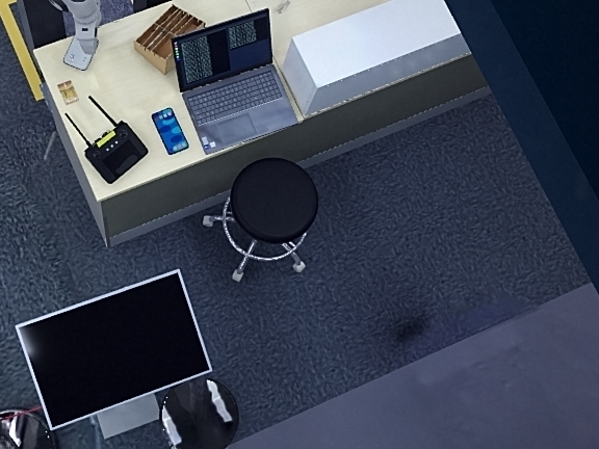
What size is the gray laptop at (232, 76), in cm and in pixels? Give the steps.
Actual size ≈ 41.9 cm
Edge pixels: (216, 24), (252, 139)
Size in the image = √((252 - 216)² + (139 - 24)²) = 121 px
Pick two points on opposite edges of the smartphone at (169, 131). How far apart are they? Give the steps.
Actual size ≈ 16.8 cm
Edge pixels: (160, 110), (179, 151)
Size in the image = √((179 - 160)² + (151 - 110)²) = 45 px
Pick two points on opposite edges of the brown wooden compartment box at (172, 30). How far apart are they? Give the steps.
Actual size ≈ 21.9 cm
Edge pixels: (147, 60), (188, 14)
Size in the image = √((188 - 147)² + (60 - 14)²) = 62 px
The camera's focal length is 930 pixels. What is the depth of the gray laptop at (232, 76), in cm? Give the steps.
Distance = focal length × actual size / size in the image = 930 × 41.9 / 121 = 322.0 cm
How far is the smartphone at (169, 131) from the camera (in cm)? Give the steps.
Distance = focal length × actual size / size in the image = 930 × 16.8 / 45 = 347.2 cm
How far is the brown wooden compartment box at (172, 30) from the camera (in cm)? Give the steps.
Distance = focal length × actual size / size in the image = 930 × 21.9 / 62 = 328.5 cm
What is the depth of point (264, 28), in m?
3.269
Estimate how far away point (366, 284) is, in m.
3.965
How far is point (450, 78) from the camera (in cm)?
371.5
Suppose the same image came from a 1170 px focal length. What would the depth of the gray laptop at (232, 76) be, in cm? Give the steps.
Distance = focal length × actual size / size in the image = 1170 × 41.9 / 121 = 405.1 cm
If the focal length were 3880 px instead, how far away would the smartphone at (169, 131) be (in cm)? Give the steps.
Distance = focal length × actual size / size in the image = 3880 × 16.8 / 45 = 1448.5 cm
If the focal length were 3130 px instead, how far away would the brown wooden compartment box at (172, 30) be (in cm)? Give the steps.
Distance = focal length × actual size / size in the image = 3130 × 21.9 / 62 = 1105.6 cm
